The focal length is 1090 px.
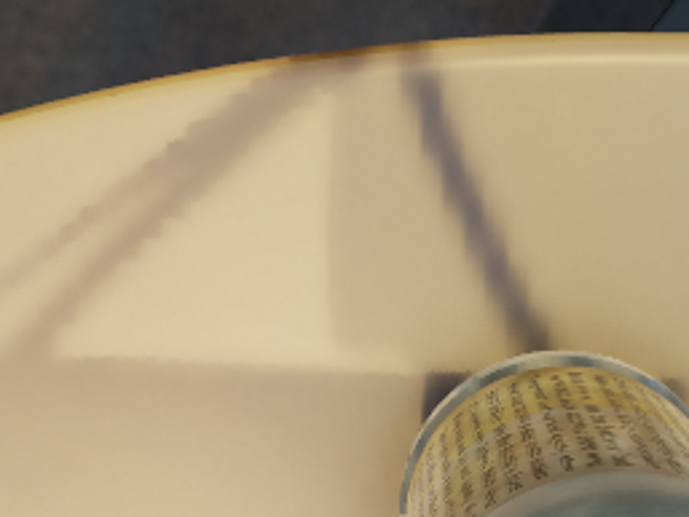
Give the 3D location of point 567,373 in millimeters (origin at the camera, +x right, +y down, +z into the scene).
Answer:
(36, 19, 175)

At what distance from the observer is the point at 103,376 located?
0.681 feet

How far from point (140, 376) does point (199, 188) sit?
0.037 meters

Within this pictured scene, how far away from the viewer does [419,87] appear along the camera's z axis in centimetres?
19.5

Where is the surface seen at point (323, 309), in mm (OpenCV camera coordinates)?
(-4, 9, 203)

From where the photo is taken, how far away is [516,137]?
195 mm

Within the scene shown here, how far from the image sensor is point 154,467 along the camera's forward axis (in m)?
0.210

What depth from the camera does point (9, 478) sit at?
0.212 meters

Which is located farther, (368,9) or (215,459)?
(368,9)

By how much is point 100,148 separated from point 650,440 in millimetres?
111

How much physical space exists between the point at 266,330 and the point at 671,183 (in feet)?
0.258

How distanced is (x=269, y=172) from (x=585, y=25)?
108.2cm

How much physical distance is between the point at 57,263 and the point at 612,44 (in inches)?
4.29

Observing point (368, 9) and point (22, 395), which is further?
point (368, 9)

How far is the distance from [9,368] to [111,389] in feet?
0.064

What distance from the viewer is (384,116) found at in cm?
19.6

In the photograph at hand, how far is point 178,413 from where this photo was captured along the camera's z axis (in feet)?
0.681

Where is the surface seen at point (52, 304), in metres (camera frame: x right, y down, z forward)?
(-0.054, 0.008, 0.206)

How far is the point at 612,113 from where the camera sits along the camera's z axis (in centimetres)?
19.4

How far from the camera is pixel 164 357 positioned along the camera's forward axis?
206 mm
